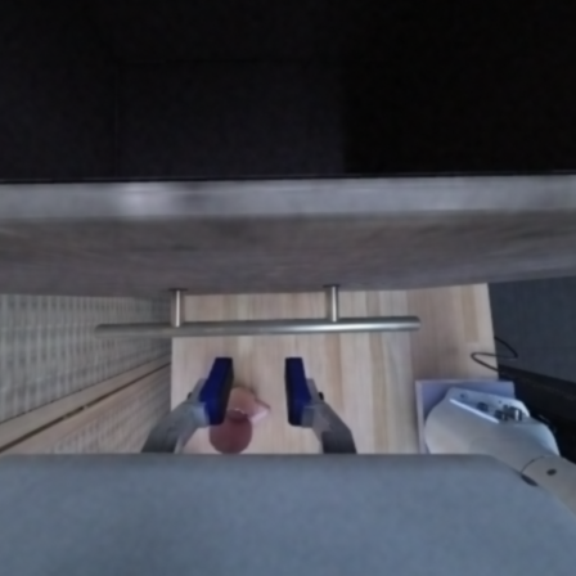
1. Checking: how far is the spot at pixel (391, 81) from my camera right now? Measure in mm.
Looks like 251 mm.
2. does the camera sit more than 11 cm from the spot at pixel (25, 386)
Yes
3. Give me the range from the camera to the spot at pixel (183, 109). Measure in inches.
About 8.6 in from the camera.
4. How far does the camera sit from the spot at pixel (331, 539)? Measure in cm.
5.1 cm from the camera.
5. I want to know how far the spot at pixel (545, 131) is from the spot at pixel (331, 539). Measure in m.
They're about 0.210 m apart.
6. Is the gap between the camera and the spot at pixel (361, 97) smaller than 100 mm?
No
